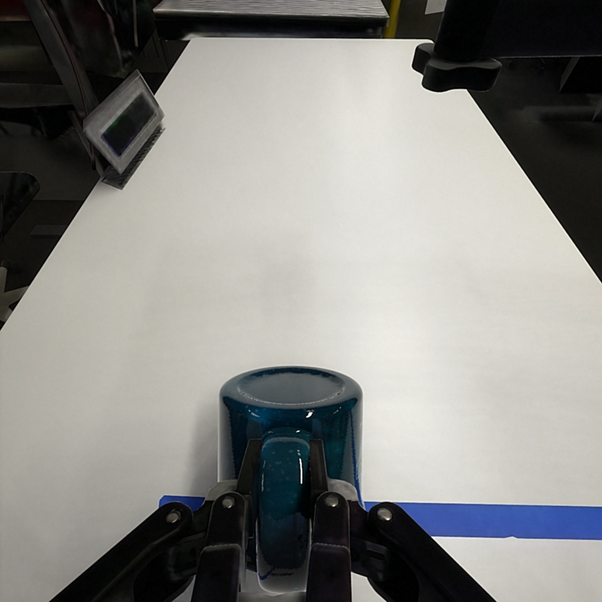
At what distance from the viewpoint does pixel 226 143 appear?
2.067 feet

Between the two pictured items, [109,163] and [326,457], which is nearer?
[326,457]

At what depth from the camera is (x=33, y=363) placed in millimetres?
352

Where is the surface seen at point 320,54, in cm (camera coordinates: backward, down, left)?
(-92.5, -71.6, -5.7)

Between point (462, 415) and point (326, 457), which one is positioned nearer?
point (326, 457)

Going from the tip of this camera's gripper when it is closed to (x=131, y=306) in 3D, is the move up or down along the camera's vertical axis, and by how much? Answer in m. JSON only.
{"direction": "up", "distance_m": 0.073}

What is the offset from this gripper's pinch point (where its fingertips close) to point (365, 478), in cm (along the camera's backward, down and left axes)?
(-12.4, 8.1, -6.6)

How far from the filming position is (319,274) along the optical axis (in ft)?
1.412

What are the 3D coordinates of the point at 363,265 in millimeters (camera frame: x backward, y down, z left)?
(-441, -49, -87)

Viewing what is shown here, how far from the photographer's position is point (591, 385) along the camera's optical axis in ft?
1.117

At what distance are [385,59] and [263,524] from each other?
44.20 inches

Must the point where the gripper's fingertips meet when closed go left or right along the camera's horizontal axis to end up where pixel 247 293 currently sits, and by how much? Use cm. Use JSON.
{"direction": "left", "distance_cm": 6.2}

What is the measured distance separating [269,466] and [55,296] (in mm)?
408

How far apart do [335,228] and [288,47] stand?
0.812 metres

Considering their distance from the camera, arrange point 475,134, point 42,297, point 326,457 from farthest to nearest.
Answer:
point 475,134 → point 42,297 → point 326,457

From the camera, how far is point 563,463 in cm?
29.6

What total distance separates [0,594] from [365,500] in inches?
11.44

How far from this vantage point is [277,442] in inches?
6.06

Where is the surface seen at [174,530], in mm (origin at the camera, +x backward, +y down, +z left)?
(-107, 77, 43)

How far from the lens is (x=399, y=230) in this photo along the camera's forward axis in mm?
483

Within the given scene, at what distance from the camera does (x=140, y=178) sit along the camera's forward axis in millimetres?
560

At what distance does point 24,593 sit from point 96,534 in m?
0.055

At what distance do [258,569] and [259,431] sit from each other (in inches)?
2.30

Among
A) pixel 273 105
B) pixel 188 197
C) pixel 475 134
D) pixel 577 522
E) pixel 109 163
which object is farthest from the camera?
pixel 273 105

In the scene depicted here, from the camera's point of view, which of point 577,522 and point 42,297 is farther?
point 42,297

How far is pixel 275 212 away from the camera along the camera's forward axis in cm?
50.6

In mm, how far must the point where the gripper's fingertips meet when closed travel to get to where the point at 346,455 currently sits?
40
